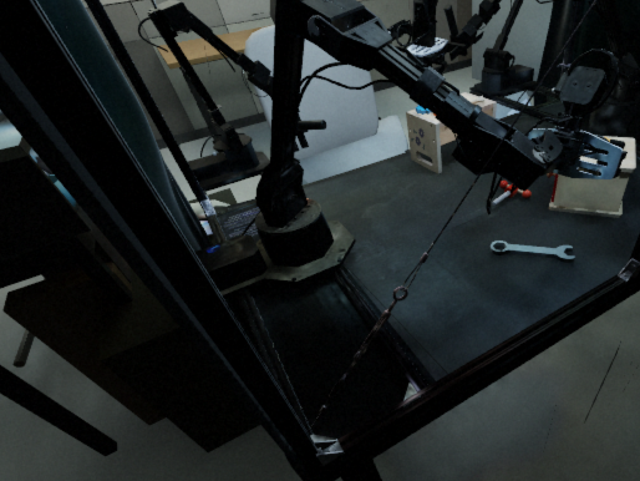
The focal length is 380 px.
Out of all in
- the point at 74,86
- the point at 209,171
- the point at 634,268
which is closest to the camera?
the point at 74,86

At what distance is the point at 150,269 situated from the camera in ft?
0.946

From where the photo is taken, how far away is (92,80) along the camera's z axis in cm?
73.8

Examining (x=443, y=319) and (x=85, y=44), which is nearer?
(x=443, y=319)

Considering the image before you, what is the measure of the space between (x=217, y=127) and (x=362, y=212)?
487mm

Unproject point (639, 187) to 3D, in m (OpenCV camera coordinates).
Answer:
(0.745, -0.128, 0.742)

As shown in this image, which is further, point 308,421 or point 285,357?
point 285,357

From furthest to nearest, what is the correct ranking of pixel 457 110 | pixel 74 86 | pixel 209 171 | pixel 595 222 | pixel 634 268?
pixel 209 171
pixel 595 222
pixel 634 268
pixel 457 110
pixel 74 86

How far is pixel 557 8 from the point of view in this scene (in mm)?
1306

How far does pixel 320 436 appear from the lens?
465mm

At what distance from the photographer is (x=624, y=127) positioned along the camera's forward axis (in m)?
0.894

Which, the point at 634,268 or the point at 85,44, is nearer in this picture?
the point at 634,268

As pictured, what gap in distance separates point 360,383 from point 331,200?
570mm

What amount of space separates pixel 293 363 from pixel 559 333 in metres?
0.432

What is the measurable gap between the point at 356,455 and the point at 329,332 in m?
0.229

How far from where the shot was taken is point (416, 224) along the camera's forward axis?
0.840 m

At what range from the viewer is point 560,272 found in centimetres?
59.8

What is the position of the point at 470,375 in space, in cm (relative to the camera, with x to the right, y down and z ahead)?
(21.1, 19.3, 46.8)

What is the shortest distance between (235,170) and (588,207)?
0.919 metres

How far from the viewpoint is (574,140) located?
473 mm

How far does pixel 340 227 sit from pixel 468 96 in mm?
561

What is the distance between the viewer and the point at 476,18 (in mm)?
1259

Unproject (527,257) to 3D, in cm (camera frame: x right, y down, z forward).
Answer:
(40.5, 3.5, 65.6)
